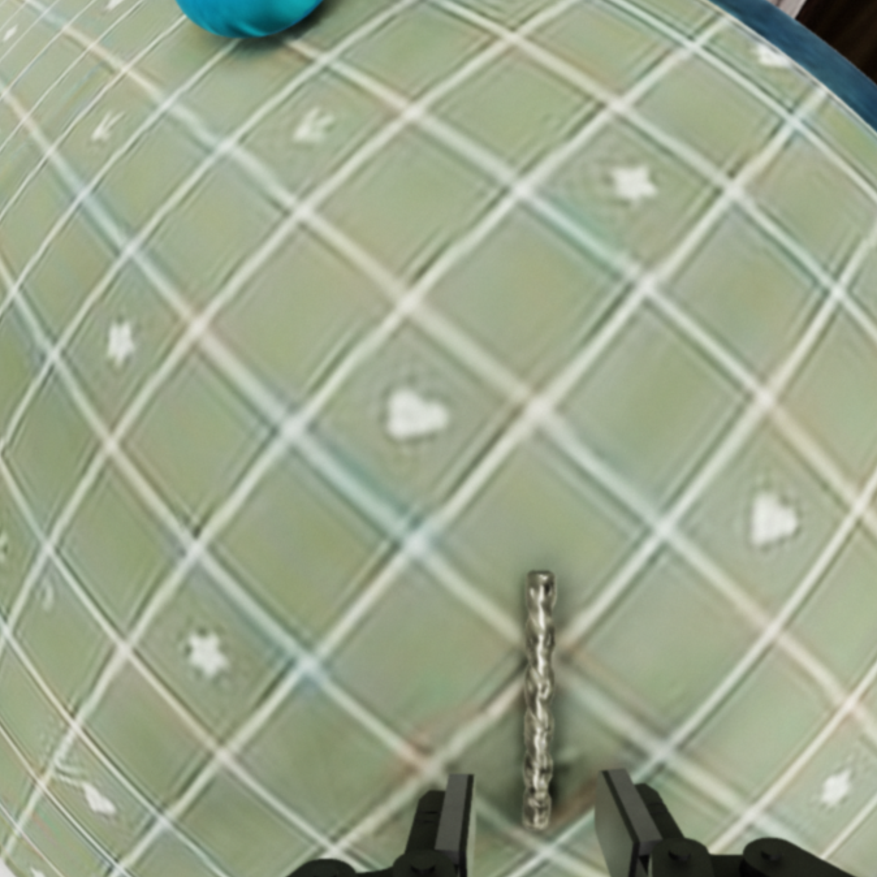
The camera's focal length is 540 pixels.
Lateral offset, tool tip to point (661,294)?
3.7 cm right

At what distance from the camera does point (273,846) appear?
~13.6 cm

How much left-right adjustment before the fingers are lined up with point (273,846)?
8.6 cm left

